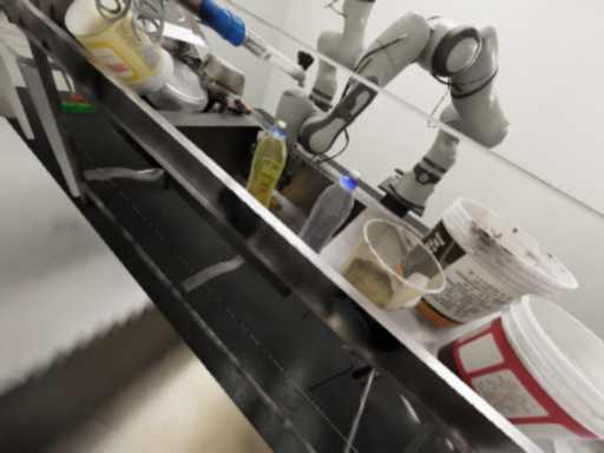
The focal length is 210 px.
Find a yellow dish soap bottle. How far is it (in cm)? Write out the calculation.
Location: (268, 151)
Opposite edges: (253, 157), (282, 168)
Span in the image = sqrt((282 - 253)^2 + (168 - 157)^2) = 31 px
True span ≈ 5.7 cm
Depth = focal length * true span / span in the image = 210 * 5.7 / 31 = 38.6 cm
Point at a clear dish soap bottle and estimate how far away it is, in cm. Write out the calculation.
Location: (313, 236)
Opposite edges: (318, 199), (345, 219)
Span in the image = sqrt((345 - 318)^2 + (219 - 199)^2) = 34 px
True span ≈ 5.6 cm
Depth = focal length * true span / span in the image = 210 * 5.6 / 34 = 34.6 cm
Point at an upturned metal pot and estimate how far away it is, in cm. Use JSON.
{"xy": [182, 86], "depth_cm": 71.0}
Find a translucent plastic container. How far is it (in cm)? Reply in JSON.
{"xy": [381, 269], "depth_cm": 29.1}
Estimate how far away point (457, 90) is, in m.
0.65
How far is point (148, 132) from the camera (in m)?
0.50
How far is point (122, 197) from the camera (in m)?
1.40
